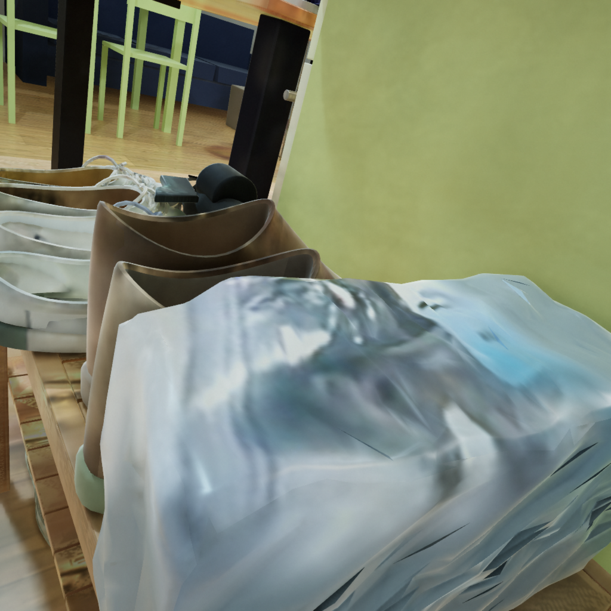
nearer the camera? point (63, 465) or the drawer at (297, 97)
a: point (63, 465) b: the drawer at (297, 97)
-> a
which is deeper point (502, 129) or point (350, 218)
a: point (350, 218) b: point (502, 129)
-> a
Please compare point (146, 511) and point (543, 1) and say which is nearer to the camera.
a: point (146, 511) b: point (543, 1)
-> a
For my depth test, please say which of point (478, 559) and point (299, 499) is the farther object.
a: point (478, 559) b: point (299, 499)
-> a
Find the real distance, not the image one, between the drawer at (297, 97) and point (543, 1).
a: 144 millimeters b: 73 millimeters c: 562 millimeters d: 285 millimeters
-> d
